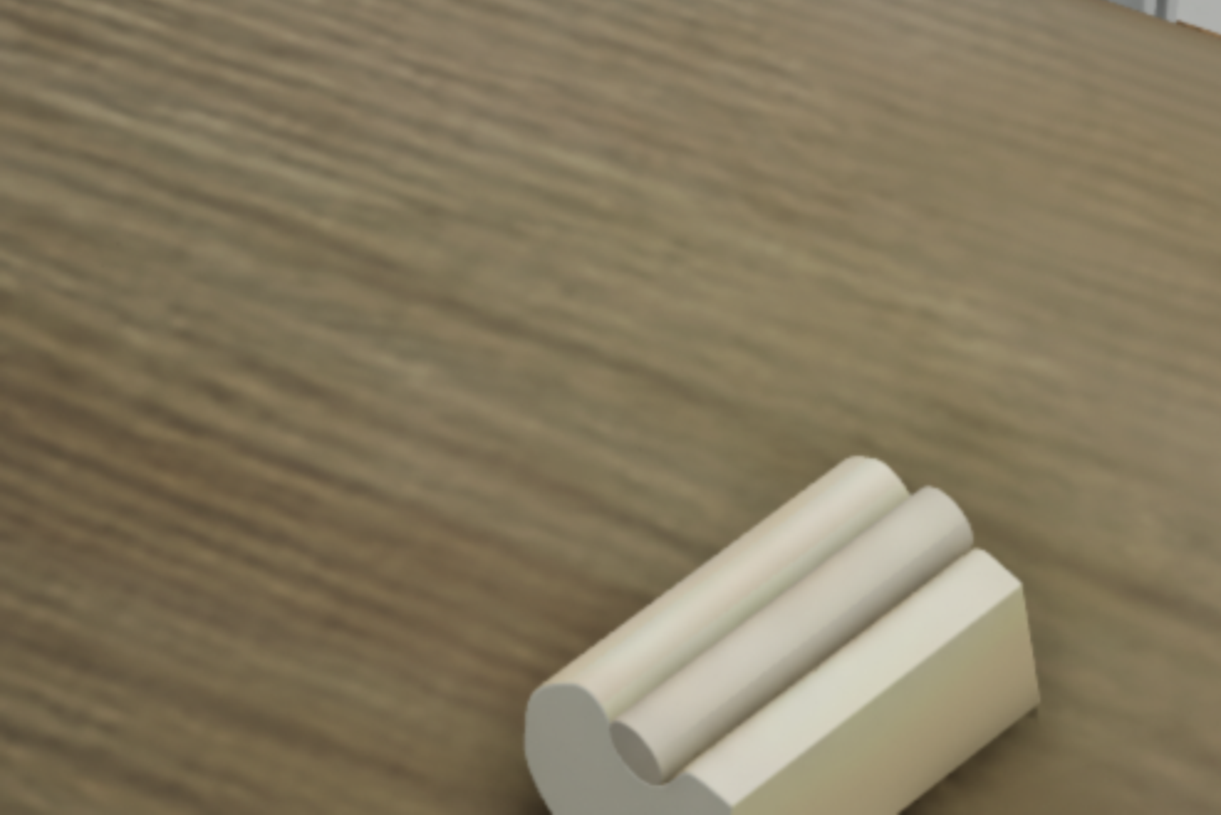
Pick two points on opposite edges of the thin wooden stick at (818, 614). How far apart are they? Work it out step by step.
Actual size ≈ 4.8 cm
Endpoints: (624, 762), (958, 508)
Size in the image = sqrt((958 - 624)^2 + (762 - 508)^2) = 420 px
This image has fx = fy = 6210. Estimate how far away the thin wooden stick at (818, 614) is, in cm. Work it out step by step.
Depth = focal length * actual size / size in the image = 6210 * 4.8 / 420 = 71.0 cm
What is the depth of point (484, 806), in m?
0.709
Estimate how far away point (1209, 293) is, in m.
0.760
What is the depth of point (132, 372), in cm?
74.7
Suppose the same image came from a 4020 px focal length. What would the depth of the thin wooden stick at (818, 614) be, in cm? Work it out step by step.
Depth = focal length * actual size / size in the image = 4020 * 4.8 / 420 = 45.9 cm
